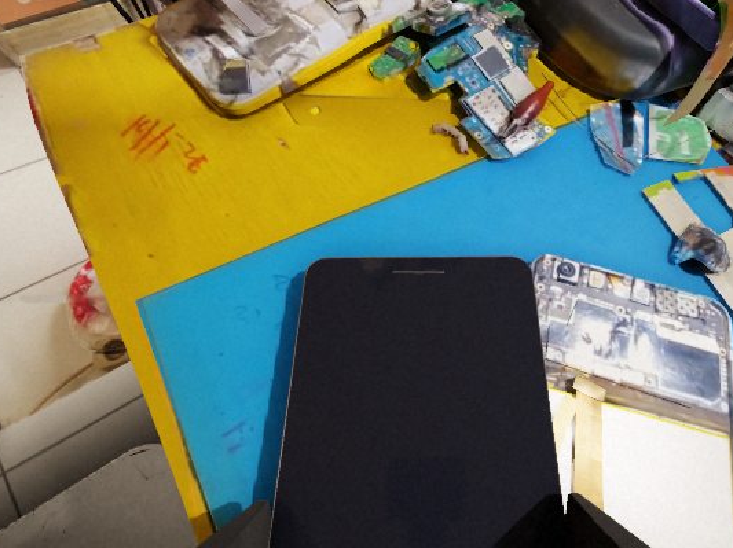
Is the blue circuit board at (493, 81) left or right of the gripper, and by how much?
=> Right 35 mm
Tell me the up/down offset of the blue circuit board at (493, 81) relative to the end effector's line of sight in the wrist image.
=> Up 126 mm
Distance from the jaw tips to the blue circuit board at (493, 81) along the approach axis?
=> 122 mm
